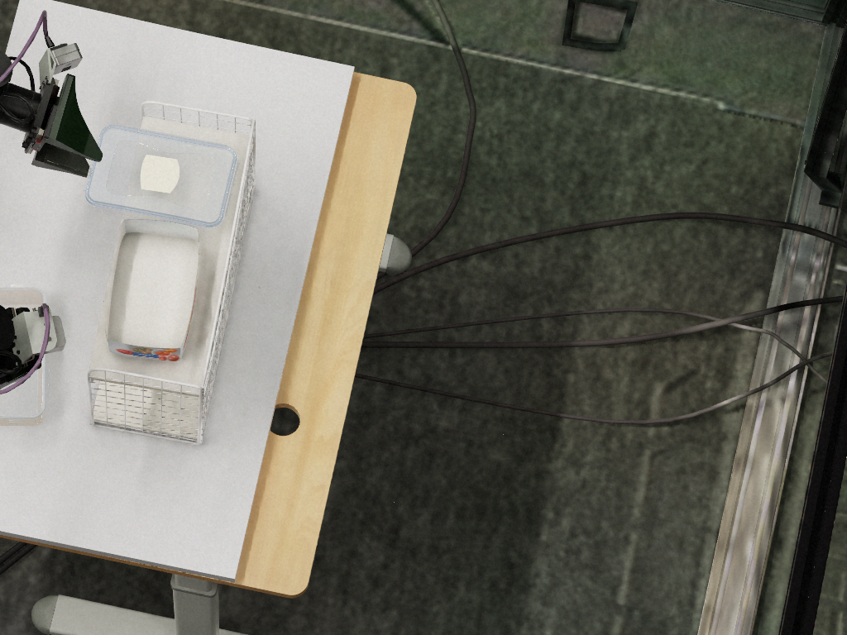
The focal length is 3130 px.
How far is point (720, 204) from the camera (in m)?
5.21
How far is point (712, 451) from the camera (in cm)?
505.5
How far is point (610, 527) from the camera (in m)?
5.00
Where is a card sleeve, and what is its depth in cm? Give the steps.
Pixel: (128, 351)
Endpoints: (143, 357), (161, 220)
Apparent span = √((161 - 143)² + (357 - 220)²) = 138 px
Actual span ≈ 19.4 cm
Depth = focal length · actual span / apparent span = 3130 · 19.4 / 138 = 440.0 cm
